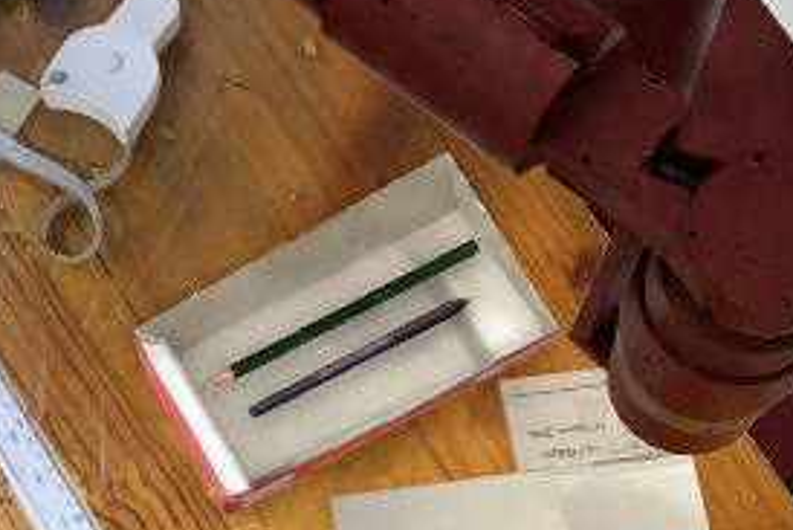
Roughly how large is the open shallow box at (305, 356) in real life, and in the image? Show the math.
Real span ≈ 19.7 cm
Edges: (176, 430), (505, 243)
Span in pixels = √((505 − 176)² + (430 − 243)²) = 378 px
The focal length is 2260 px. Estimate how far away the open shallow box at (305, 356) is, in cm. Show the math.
Distance from the camera = focal length × real span ÷ span in pixels = 2260 × 19.7 ÷ 378 = 117.8 cm
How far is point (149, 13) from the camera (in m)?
1.183
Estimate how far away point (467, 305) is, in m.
1.147
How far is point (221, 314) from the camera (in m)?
1.139
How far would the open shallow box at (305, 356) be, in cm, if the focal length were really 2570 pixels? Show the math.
Distance from the camera = focal length × real span ÷ span in pixels = 2570 × 19.7 ÷ 378 = 133.9 cm
